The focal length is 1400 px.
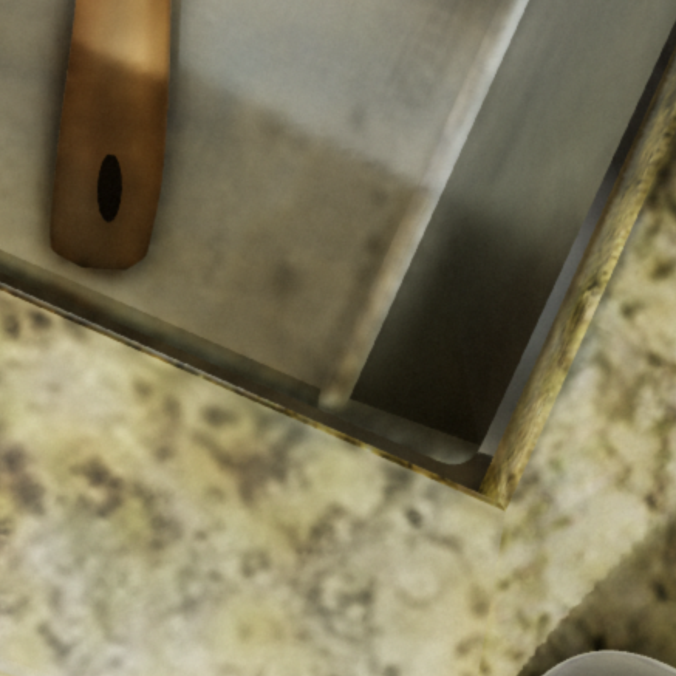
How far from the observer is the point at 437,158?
49.9cm

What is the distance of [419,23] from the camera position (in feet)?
1.626

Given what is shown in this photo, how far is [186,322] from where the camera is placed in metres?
0.479

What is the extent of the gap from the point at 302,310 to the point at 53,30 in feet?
0.402

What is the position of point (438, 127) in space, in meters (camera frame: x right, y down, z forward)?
(0.035, -0.072, 0.499)

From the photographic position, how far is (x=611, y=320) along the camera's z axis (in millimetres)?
353

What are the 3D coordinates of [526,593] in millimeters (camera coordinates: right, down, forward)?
(48, 65, 351)

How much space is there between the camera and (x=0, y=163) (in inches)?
18.14

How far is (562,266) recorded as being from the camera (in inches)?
14.54

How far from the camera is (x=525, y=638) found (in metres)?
0.352

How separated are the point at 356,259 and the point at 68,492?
0.648ft

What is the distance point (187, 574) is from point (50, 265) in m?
0.170

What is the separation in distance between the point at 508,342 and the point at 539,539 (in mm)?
57

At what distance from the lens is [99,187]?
458mm
